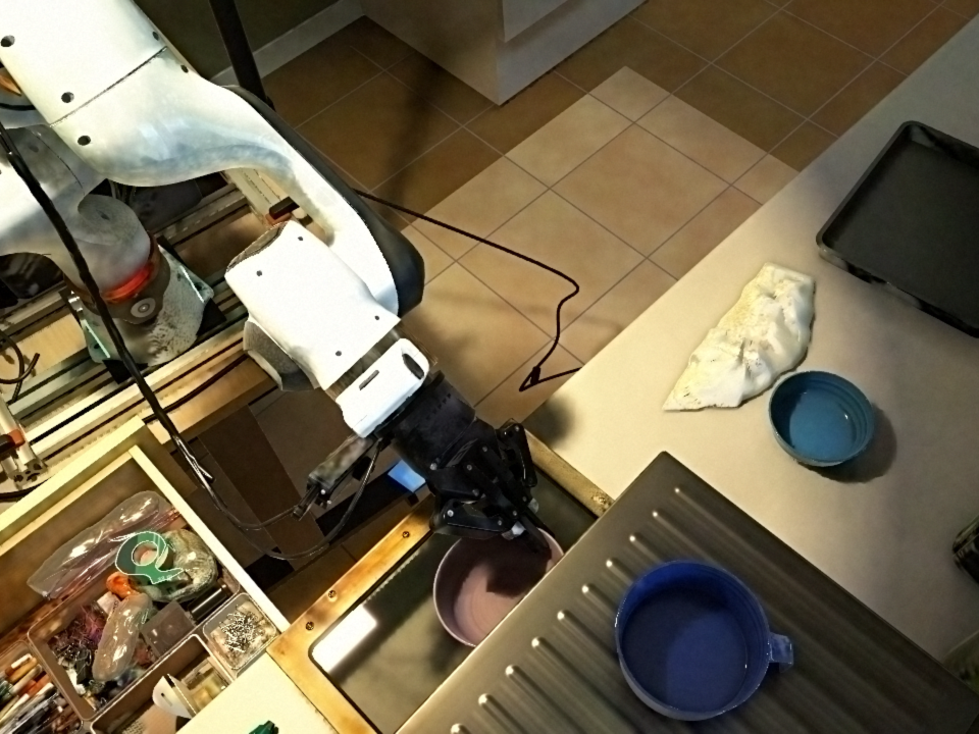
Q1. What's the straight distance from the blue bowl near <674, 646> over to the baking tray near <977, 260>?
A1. 77.7 cm

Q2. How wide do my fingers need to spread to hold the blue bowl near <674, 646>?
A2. 11.1 cm

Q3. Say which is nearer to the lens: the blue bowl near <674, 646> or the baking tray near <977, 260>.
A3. the blue bowl

